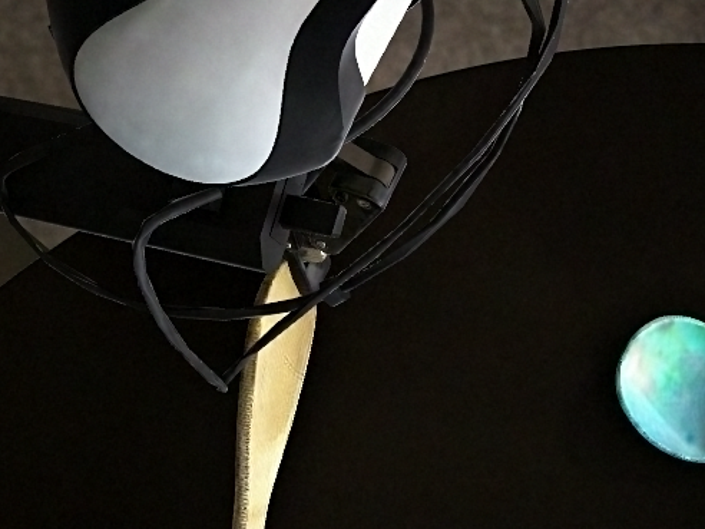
A string stretched from the spot at (641, 247) to the turquoise spoon at (659, 383) would measure 7 cm.
The distance from the spot at (483, 443) to the spot at (419, 134) is 14 cm.
Relative to the camera, the turquoise spoon at (659, 383) sits at a depth of 93 cm.
Between the spot at (48, 420) and the spot at (371, 270), the lens is nearest to the spot at (371, 270).
